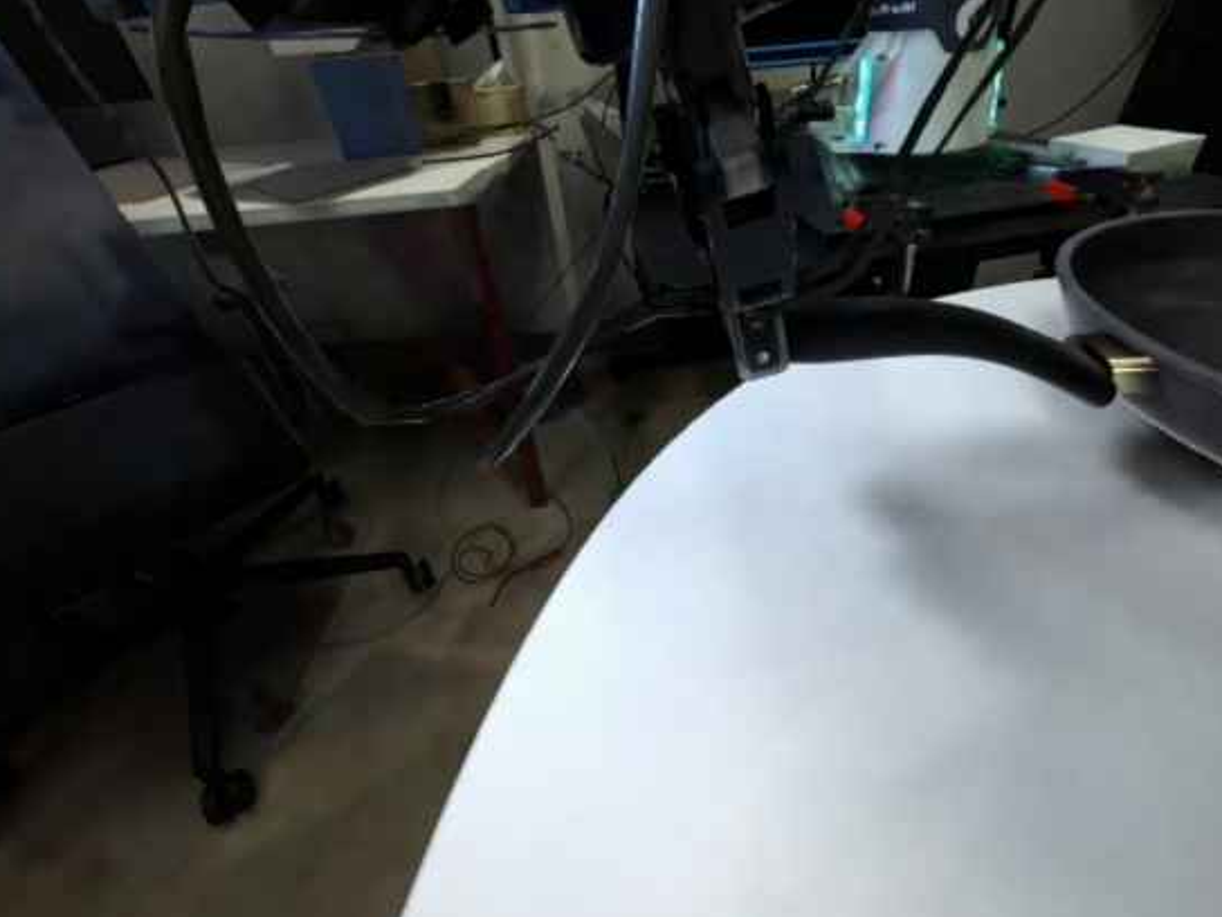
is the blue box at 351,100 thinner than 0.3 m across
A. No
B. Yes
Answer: B
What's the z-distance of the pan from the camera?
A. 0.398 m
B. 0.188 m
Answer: A
